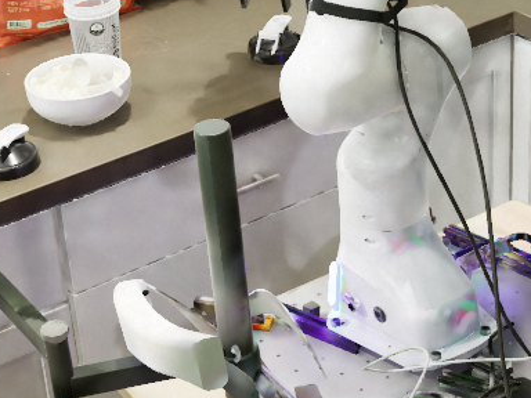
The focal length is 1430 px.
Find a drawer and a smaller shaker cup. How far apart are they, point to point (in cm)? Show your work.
Drawer: pixel (156, 228), depth ≈ 220.9 cm
Smaller shaker cup: pixel (103, 8), depth ≈ 229.9 cm
Gap across the image ≈ 35.6 cm
Depth gap = 229.9 - 220.9 = 9.0 cm
Straight-line distance = √(gap across the image² + depth gap²) = √(35.6² + 9.0²) = 36.7 cm
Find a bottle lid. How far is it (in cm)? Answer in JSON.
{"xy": [8, 151], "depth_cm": 208.7}
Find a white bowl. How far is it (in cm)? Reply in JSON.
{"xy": [105, 102], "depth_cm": 216.4}
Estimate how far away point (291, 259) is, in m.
2.382
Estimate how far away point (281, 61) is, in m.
2.344
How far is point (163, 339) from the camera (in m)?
1.356
